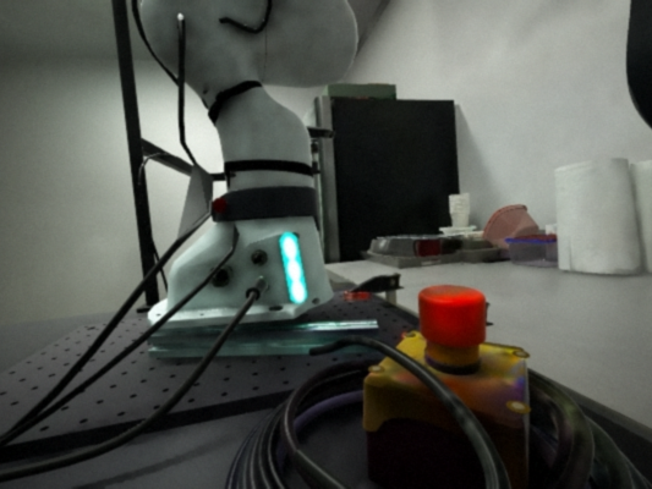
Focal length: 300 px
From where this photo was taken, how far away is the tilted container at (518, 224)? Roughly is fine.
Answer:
Estimated at 107 cm.
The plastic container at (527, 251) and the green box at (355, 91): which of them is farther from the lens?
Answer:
I think the green box.
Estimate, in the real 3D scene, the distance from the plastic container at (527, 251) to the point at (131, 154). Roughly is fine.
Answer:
Somewhere around 110 cm.
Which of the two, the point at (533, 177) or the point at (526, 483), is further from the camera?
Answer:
The point at (533, 177) is further.
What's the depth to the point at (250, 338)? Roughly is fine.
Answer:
About 32 cm.
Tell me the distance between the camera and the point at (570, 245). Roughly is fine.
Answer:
84 cm, roughly.
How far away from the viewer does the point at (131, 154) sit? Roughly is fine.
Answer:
Depth: 56 cm.
